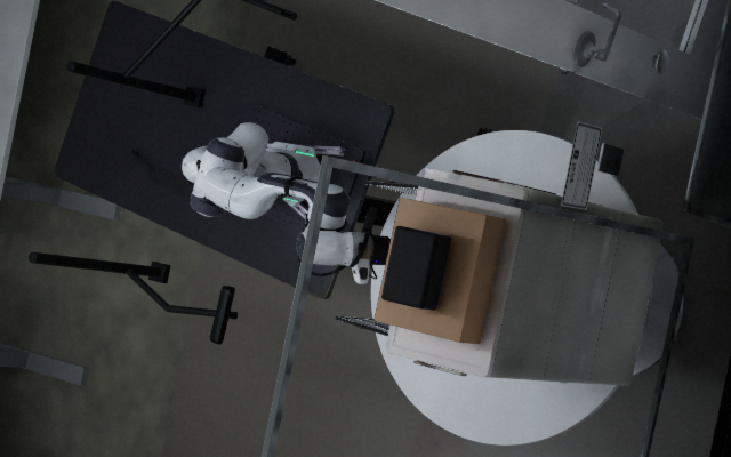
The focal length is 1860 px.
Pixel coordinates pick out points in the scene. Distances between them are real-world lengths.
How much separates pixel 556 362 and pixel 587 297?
201 mm

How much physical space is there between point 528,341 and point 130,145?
1.96 meters

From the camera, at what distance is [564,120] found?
20.201ft

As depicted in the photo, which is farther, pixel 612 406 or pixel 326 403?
pixel 326 403

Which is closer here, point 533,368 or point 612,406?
point 533,368

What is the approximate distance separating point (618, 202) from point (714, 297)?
0.77 metres

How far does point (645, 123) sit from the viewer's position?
19.679 ft

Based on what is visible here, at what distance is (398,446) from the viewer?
6393mm

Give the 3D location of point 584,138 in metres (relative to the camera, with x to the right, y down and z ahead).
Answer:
(0.541, -0.222, 4.605)

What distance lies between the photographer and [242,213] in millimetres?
4843

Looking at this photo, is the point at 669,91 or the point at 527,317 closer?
the point at 527,317

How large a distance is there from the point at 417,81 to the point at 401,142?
218 mm

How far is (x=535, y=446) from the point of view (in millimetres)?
6110

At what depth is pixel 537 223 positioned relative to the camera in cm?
452.5

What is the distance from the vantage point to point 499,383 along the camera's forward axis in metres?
5.36

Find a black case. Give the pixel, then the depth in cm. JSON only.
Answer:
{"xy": [406, 271], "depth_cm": 440.5}

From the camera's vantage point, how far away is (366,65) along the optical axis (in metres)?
6.60

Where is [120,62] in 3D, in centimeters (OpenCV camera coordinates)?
(-80.6, -54.7, 612.2)
